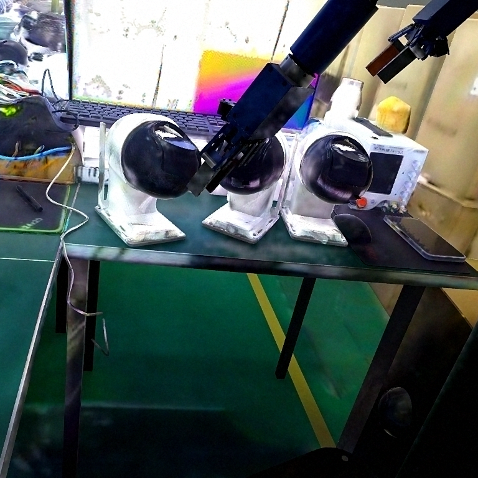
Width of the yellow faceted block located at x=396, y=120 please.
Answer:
Just about 7.4 cm.
